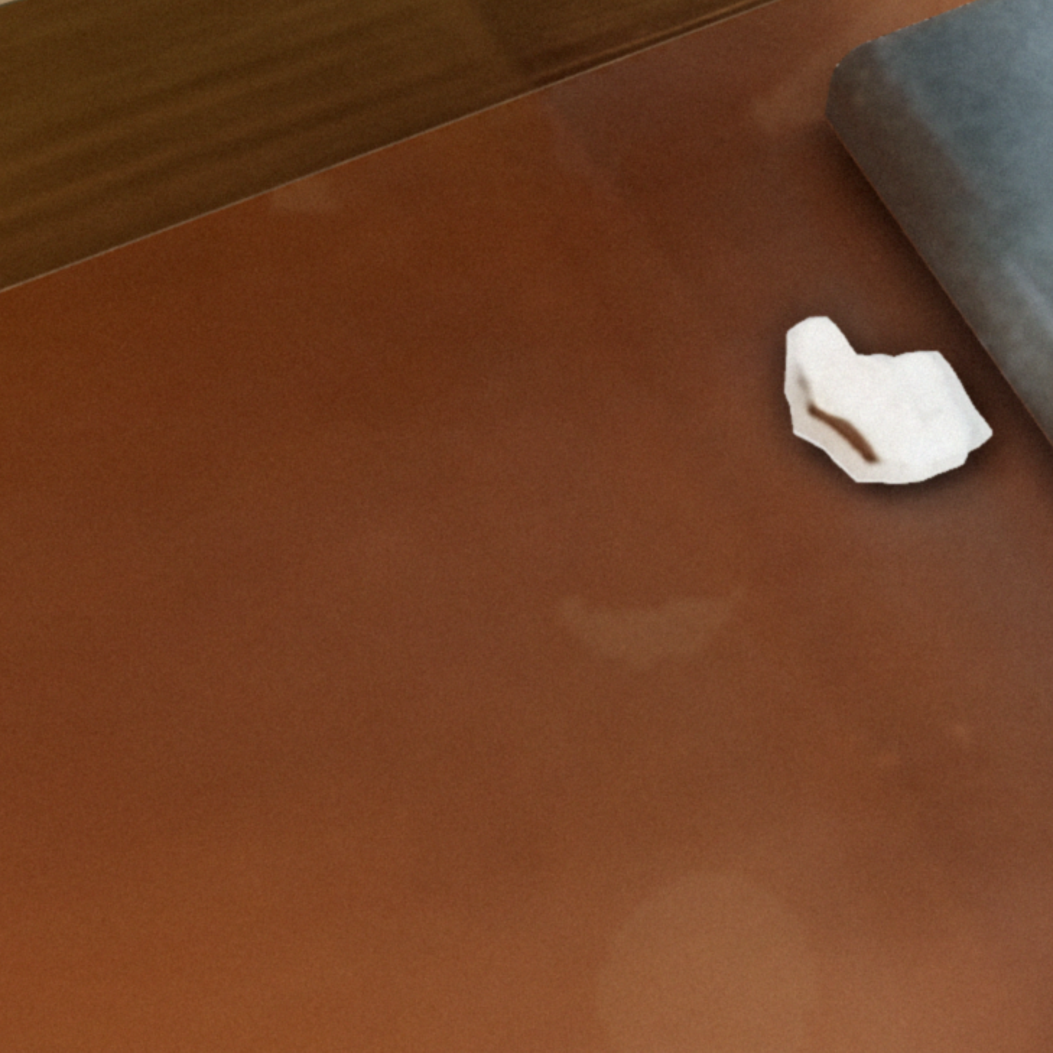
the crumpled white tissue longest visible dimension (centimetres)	4.1
